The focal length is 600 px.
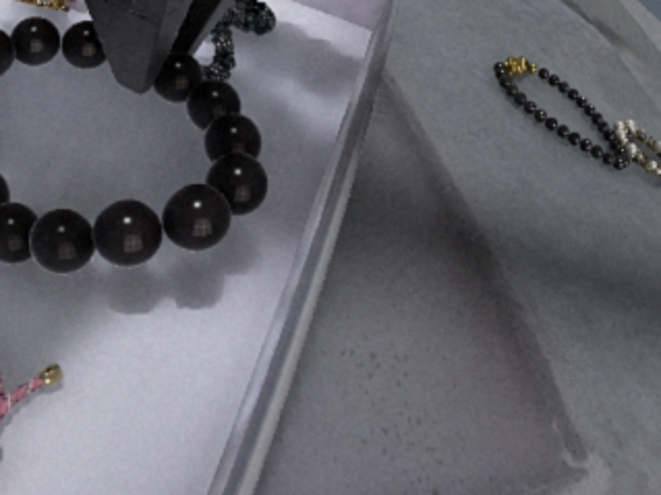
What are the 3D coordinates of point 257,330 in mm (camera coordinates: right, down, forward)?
(-18, 20, 145)

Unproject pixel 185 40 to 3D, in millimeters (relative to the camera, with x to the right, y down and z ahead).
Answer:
(-41, -60, 161)

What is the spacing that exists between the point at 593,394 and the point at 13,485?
0.160 m

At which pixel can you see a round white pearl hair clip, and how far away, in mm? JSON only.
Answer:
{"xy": [630, 148], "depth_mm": 266}

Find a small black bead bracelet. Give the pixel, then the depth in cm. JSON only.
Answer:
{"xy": [572, 139], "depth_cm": 25.9}

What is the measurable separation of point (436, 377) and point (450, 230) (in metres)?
0.058

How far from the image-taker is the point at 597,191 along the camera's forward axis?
0.804 ft

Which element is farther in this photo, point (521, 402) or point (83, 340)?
point (521, 402)

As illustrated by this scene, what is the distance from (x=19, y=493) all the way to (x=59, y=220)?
0.059m

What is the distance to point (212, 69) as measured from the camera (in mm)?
197

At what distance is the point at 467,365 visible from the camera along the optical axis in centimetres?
16.4

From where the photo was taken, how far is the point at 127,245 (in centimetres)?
12.1

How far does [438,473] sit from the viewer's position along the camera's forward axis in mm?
140

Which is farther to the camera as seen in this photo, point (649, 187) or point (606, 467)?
point (649, 187)

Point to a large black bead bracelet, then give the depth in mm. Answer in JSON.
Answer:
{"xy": [197, 210], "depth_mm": 125}

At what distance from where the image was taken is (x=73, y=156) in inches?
6.40

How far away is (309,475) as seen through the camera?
0.130m

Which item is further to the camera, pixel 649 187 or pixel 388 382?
pixel 649 187

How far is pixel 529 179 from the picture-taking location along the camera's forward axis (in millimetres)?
233

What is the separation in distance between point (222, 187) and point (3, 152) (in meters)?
0.075
